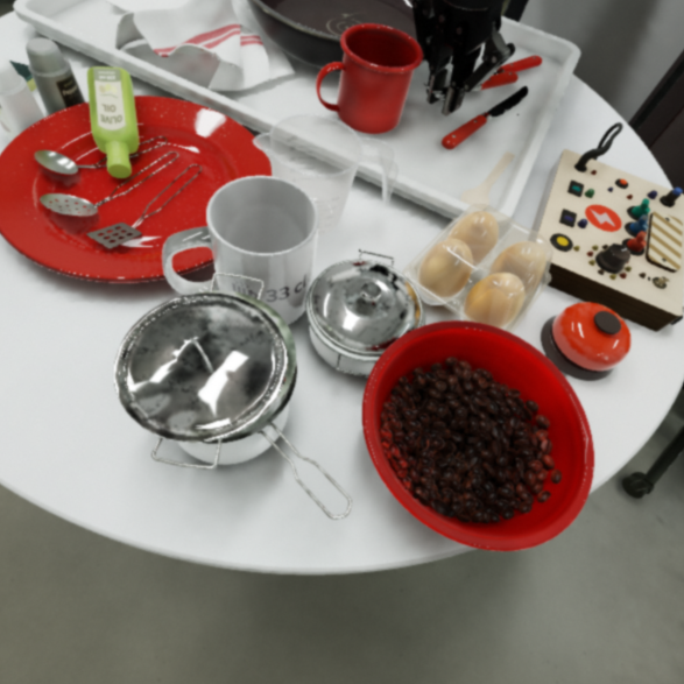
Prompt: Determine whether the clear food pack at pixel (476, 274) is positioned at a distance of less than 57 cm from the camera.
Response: Yes.

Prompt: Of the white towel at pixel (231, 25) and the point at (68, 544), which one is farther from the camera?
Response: The point at (68, 544).

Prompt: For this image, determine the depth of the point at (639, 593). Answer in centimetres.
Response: 100.3 cm.

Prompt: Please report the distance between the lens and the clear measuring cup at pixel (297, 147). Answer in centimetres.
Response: 41.7 cm.

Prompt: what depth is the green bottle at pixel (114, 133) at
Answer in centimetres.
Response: 42.1 cm.

